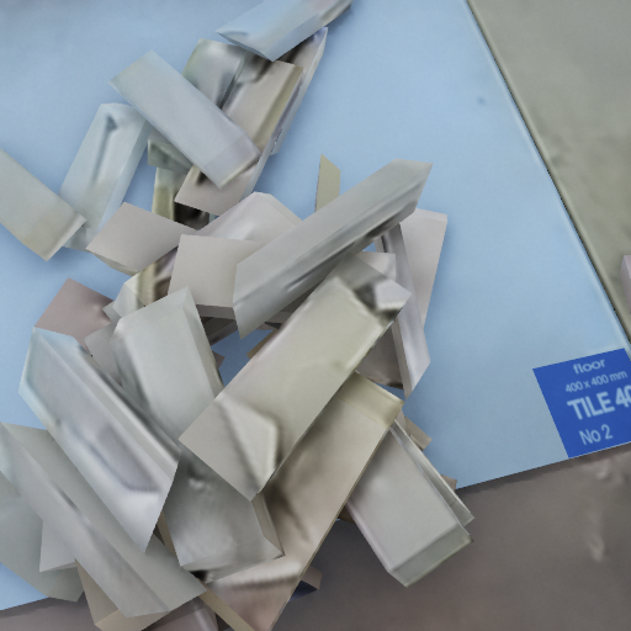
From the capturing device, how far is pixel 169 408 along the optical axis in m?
0.163

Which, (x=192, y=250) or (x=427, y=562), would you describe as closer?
(x=427, y=562)

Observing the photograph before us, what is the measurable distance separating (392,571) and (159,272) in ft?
0.477

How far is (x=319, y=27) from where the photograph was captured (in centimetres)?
28.0

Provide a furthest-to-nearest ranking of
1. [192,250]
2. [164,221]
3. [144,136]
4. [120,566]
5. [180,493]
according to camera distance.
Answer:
[144,136]
[164,221]
[192,250]
[180,493]
[120,566]

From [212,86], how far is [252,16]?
4.9 centimetres

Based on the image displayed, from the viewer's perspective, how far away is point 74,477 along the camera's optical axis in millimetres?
163

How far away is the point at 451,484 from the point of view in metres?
0.208

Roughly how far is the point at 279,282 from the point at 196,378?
44 mm

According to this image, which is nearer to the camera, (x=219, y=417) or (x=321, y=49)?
(x=219, y=417)

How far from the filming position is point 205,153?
236 millimetres

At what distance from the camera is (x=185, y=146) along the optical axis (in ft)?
0.779

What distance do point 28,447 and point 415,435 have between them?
5.79 inches

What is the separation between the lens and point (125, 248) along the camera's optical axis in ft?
0.702

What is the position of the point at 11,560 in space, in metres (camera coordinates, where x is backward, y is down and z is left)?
(-0.201, 0.106, 0.131)

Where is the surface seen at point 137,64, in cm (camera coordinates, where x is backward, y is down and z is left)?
(-25.6, -13.8, 9.8)

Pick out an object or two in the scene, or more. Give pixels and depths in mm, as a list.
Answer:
- block (327, 343): 164 mm

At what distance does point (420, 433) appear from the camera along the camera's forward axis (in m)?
0.201
